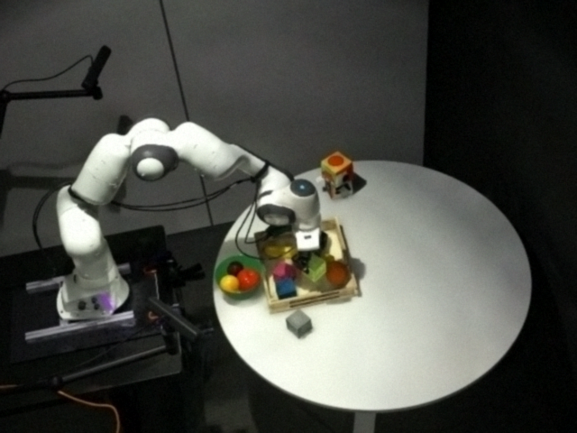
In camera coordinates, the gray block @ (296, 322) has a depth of 2.61 metres.
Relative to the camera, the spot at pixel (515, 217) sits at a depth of 3.04 metres.
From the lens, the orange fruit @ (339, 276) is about 2.71 metres away.
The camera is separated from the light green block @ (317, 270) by 2.65 metres.
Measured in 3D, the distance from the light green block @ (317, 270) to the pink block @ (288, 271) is 0.13 metres.
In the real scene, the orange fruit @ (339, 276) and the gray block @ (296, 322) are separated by 0.21 metres, point to point.
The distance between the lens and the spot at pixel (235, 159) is 2.37 metres.
